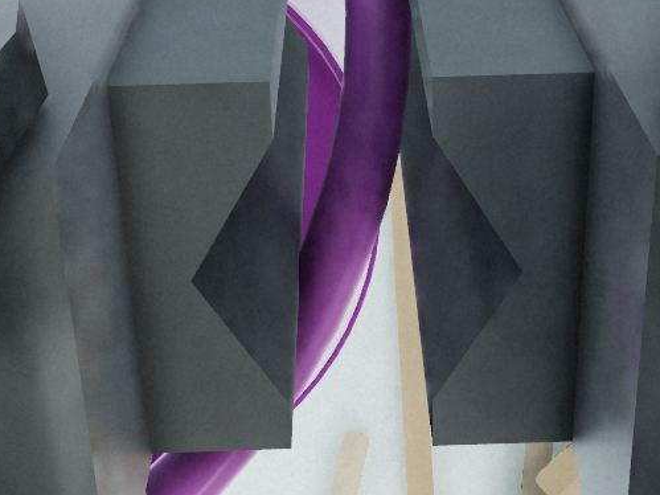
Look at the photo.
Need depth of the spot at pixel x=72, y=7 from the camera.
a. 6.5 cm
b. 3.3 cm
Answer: a.
